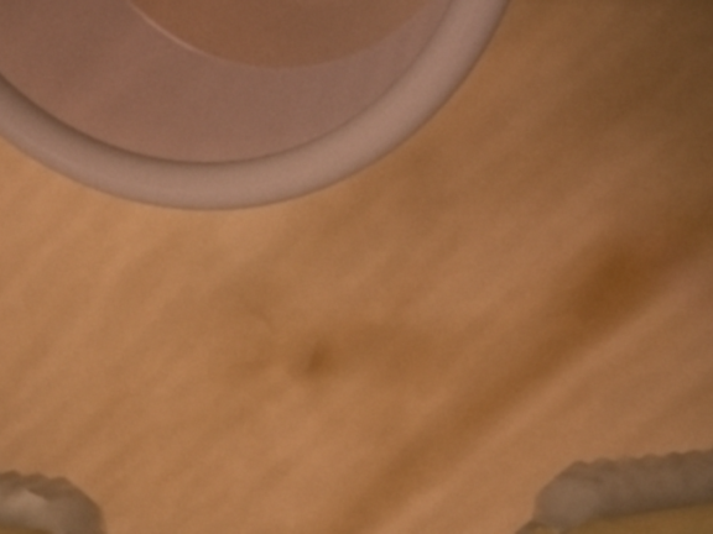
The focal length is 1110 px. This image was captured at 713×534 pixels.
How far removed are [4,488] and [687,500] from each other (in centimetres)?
8.3

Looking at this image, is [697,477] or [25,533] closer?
[25,533]

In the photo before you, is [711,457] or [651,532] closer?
[651,532]

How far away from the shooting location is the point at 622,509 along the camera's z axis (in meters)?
0.128

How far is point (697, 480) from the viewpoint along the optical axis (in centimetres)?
14.3

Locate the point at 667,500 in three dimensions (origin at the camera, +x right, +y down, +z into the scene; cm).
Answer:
(3.7, 2.8, 13.5)

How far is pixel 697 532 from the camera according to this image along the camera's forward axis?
5.10 inches

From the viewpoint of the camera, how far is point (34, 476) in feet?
0.446

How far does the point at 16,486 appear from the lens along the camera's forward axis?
133 millimetres

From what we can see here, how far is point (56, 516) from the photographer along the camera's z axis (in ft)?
0.406

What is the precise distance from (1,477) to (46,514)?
18 mm

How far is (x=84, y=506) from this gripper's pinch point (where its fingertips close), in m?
0.081

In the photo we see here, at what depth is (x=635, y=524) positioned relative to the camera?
12.5 cm

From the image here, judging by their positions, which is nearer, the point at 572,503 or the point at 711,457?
the point at 572,503

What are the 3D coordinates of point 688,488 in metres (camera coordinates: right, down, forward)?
(0.041, 0.028, 0.140)

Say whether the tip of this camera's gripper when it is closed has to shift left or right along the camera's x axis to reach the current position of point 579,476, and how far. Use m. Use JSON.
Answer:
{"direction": "right", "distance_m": 0.033}

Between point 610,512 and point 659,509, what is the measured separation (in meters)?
0.010

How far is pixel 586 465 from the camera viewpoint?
5.23 inches

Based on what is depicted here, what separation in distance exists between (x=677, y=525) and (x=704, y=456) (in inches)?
1.19

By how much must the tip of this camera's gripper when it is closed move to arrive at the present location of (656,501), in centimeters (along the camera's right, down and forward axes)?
(4.2, -1.6, -7.0)

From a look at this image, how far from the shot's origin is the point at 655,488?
5.30 inches

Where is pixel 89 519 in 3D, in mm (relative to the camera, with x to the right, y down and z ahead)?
(-30, 29, 126)

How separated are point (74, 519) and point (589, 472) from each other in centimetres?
6.0
